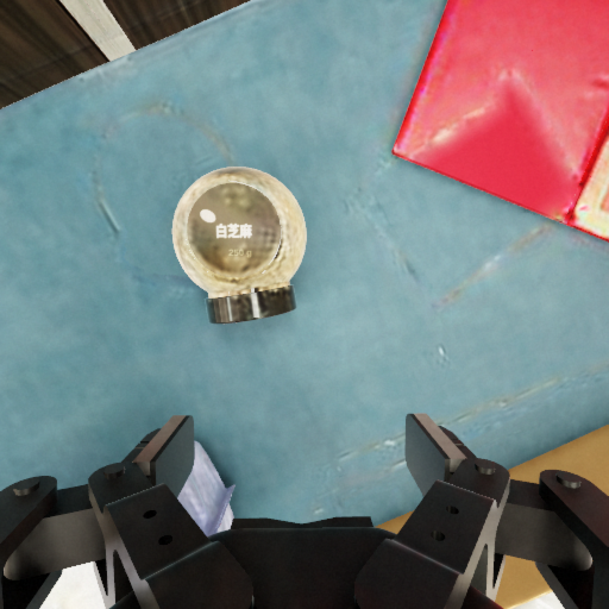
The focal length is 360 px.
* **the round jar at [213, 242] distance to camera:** 222 mm
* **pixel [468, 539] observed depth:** 64 mm
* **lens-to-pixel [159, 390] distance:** 302 mm
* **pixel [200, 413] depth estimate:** 306 mm
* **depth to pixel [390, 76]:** 286 mm
